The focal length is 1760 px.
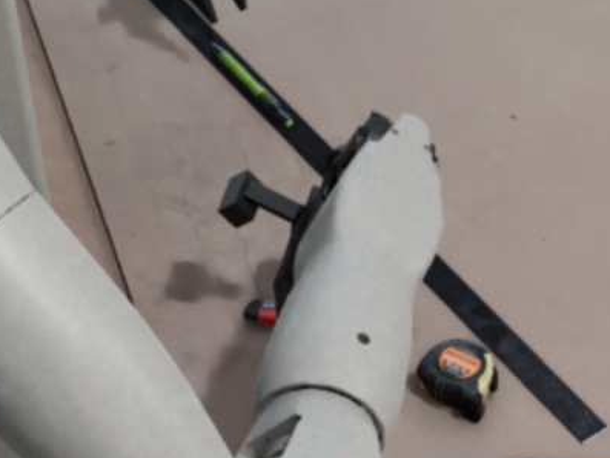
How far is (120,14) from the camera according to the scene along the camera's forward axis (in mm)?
1970

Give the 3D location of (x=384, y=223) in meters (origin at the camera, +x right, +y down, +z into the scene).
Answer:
(0.061, -0.004, 1.354)

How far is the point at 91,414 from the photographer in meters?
1.046

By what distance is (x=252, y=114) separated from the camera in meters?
1.860

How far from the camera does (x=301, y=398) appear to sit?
1.205m

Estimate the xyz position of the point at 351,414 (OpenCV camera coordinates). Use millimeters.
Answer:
(31, 126, 1198)

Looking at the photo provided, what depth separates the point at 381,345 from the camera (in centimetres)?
125.3

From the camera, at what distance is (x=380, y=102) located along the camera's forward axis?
1.871m

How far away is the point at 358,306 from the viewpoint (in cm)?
126.9

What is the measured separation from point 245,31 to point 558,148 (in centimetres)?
37.6

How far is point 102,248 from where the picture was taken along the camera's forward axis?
1.743 meters

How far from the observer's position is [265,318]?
1658 millimetres

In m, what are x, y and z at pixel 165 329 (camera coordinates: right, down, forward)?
(-0.130, 0.094, 1.661)

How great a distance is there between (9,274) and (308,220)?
56.1cm

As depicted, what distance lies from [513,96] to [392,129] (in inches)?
18.42
